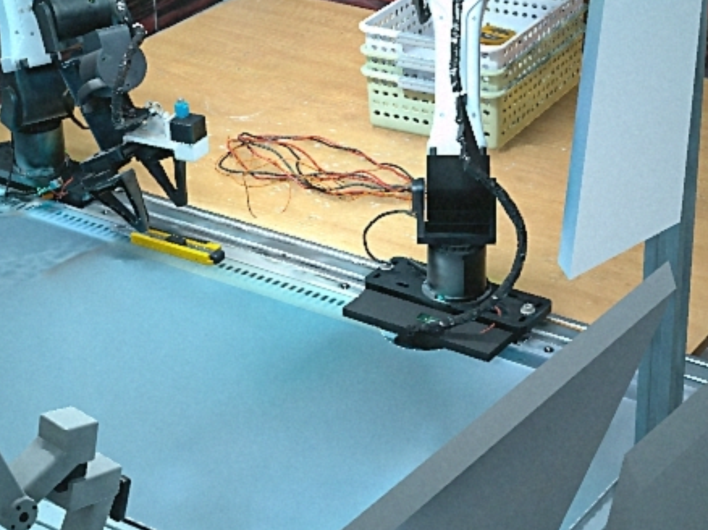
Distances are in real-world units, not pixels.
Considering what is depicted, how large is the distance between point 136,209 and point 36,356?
0.231 meters

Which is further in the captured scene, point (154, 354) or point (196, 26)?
point (196, 26)

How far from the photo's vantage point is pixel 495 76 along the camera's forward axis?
7.116ft

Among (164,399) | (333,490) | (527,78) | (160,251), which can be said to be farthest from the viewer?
(527,78)

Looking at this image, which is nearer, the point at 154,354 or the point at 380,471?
the point at 380,471

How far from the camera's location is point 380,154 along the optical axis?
223.0 centimetres

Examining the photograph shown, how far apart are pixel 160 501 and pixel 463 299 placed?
1.393ft

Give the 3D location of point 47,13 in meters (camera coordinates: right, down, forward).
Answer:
(-0.337, -0.277, 1.898)

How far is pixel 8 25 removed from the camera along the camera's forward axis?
80.93 inches

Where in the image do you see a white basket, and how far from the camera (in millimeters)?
[521,26], 2429 millimeters

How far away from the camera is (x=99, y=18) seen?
191.9cm

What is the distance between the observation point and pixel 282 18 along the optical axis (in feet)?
8.811

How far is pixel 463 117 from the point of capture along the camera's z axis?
69.93 inches

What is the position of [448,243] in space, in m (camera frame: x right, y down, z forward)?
(0.098, -0.023, 1.800)

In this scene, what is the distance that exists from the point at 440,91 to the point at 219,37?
87.1 cm

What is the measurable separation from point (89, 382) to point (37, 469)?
1.543 ft

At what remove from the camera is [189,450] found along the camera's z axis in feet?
5.334

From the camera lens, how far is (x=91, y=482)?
131.1 cm

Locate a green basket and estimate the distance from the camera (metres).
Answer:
[526,115], 2.272 metres
